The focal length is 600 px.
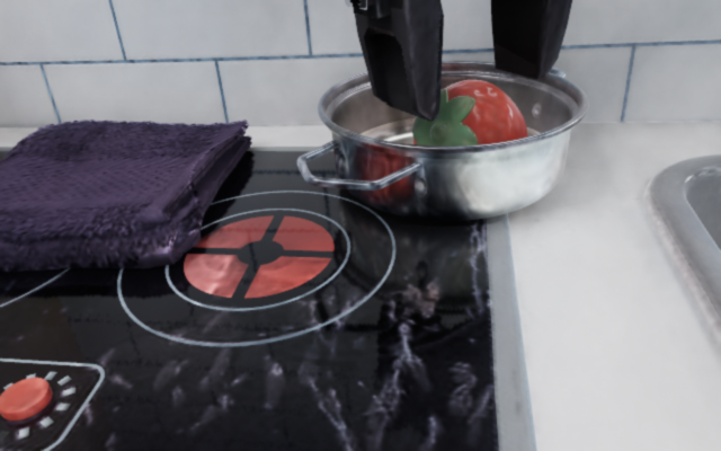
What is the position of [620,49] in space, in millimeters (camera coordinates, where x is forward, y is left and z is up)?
(274, -118, 80)

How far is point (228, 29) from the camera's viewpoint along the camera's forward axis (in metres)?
0.30

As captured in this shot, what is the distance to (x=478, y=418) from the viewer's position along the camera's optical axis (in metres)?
0.14

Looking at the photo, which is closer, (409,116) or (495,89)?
(495,89)

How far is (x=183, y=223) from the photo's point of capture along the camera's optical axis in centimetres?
20.9

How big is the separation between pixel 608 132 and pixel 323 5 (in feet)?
0.48

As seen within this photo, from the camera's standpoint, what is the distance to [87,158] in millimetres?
254

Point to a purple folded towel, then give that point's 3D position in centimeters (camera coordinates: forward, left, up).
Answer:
[144,174], at (23.4, 8.4, 2.0)

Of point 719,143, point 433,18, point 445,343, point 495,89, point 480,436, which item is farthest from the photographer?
point 719,143

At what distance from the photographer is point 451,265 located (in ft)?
0.62

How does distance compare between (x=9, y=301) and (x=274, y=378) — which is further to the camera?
(x=9, y=301)

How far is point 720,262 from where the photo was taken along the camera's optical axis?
0.18 meters

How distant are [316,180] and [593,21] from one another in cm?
16.7

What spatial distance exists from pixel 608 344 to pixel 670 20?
0.577ft

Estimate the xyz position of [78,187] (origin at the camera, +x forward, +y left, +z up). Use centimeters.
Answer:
(23.0, 10.8, 1.4)

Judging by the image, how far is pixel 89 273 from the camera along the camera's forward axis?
198 millimetres

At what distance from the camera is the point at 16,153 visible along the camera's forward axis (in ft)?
0.88

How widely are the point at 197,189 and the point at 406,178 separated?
3.28 inches
